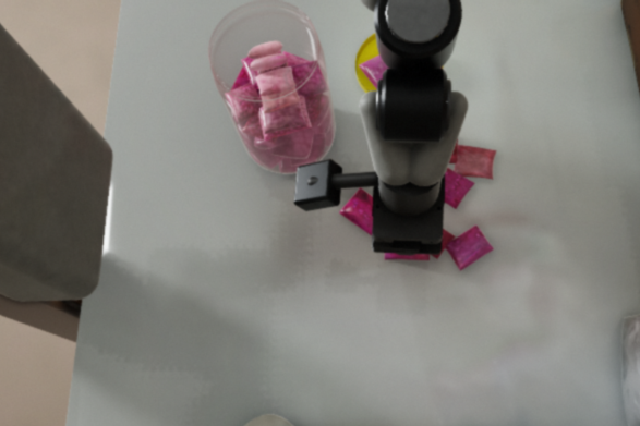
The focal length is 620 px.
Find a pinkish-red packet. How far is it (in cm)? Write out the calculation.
Pixel: (480, 159)
Endpoints: (458, 159), (492, 165)
Apparent size = sqrt((492 - 458)**2 + (165 - 159)**2) = 35 px
True size ~ 4.1 cm
Distance = focal length * true size / apparent size = 620 * 4.1 / 35 = 72.6 cm
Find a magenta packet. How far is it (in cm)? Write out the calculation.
Pixel: (460, 245)
Endpoints: (452, 258), (485, 236)
Apparent size = sqrt((485 - 452)**2 + (258 - 236)**2) = 40 px
True size ~ 4.6 cm
Distance = focal length * true size / apparent size = 620 * 4.6 / 40 = 71.3 cm
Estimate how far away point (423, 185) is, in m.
0.53
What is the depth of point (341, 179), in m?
0.57
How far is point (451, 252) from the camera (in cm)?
71.8
